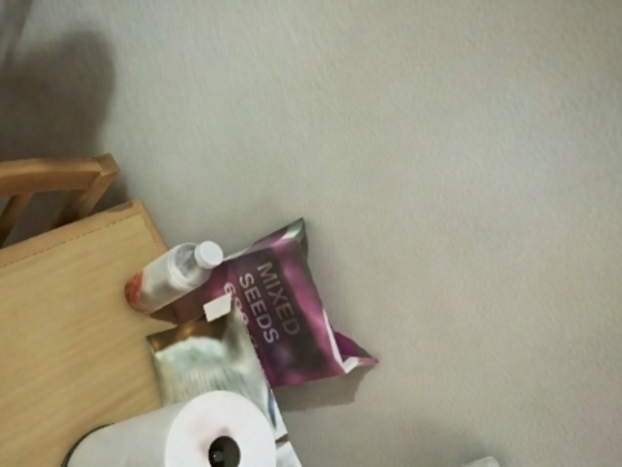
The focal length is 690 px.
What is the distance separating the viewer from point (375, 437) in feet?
3.30

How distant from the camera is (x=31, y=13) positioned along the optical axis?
1.19 metres

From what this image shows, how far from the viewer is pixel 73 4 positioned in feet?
3.64

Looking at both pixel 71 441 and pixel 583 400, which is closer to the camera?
pixel 583 400

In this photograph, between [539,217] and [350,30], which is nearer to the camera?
[539,217]

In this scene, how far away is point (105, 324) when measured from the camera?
1.05 metres

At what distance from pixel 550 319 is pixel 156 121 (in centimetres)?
65.3

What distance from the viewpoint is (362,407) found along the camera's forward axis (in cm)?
100.3

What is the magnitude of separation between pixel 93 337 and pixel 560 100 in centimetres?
72.6

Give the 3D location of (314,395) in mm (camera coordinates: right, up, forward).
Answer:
(5, -247, 1059)

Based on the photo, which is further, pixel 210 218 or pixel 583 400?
pixel 210 218

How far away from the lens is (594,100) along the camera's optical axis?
657 mm

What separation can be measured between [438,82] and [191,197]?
0.48m

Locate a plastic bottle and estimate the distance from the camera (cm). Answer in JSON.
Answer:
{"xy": [145, 287], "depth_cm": 103.1}

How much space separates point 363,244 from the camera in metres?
0.90

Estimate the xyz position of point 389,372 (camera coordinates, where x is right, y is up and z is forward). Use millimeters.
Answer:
(108, -191, 946)

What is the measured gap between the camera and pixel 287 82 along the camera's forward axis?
0.89 m

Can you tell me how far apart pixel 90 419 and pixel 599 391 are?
0.68 metres
